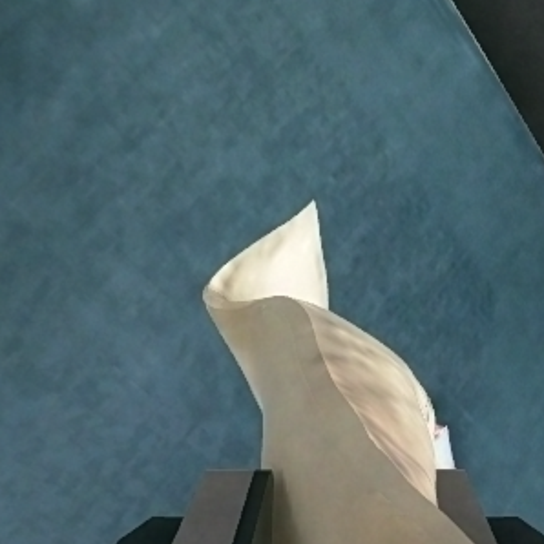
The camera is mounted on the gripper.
which one closer to camera, the spot at pixel (481, 22) or the spot at pixel (154, 418)?
the spot at pixel (154, 418)
Give the 3D distance separating the spot at pixel (154, 418) and the spot at pixel (471, 17).
approx. 0.31 m
0.5 m — is the spot at pixel (457, 415) closer than that to the camera?
yes
From this vantage point, how far off is the spot at pixel (471, 17)?
approx. 0.48 m
In the actual world, the spot at pixel (30, 143) is how far from the spot at pixel (481, 22)?
approx. 0.31 m
Calculate the distance from the spot at pixel (457, 378) to the spot at pixel (475, 103).
approx. 0.12 m
